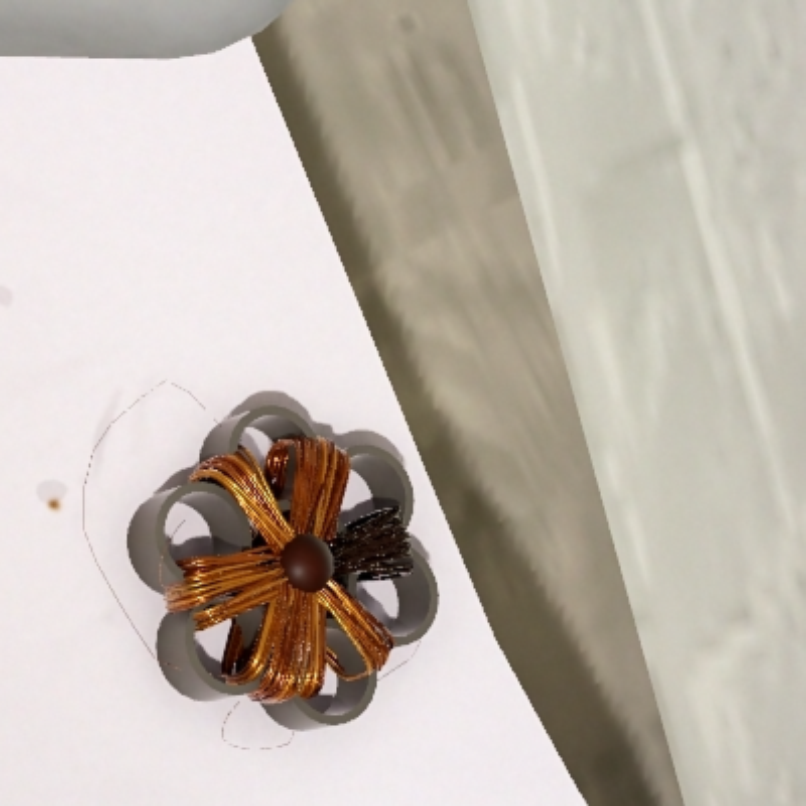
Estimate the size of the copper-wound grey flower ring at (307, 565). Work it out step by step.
True span ≈ 6.5 cm
Edges: (241, 415), (327, 726)
Apparent span = √((327 − 241)² + (726 − 415)²) = 323 px
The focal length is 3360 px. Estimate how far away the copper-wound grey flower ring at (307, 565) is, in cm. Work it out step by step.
Depth = focal length × true span ÷ apparent span = 3360 × 6.5 ÷ 323 = 67.6 cm
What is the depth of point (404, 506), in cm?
69.0
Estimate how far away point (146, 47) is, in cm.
24.2
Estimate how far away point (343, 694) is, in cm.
68.6
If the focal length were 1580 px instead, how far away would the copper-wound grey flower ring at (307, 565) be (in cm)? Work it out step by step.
Depth = focal length × true span ÷ apparent span = 1580 × 6.5 ÷ 323 = 31.8 cm
